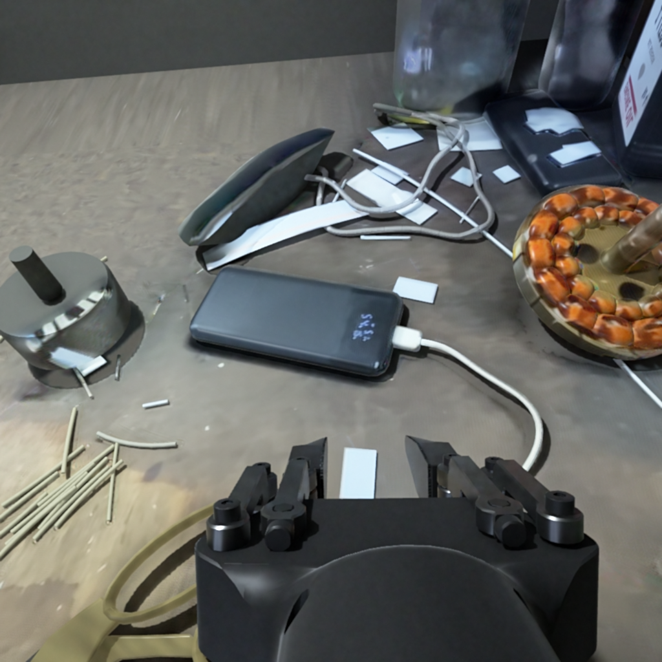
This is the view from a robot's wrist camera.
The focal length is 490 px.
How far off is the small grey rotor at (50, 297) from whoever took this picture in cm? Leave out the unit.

32.3

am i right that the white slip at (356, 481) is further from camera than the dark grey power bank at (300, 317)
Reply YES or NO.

NO

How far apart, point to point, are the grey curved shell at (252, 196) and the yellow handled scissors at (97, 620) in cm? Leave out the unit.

28.8

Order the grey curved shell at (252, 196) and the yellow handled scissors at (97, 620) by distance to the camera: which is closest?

yellow handled scissors

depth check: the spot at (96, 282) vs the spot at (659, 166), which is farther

spot at (659, 166)

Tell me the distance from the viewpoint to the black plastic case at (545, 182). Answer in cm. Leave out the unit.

40.5

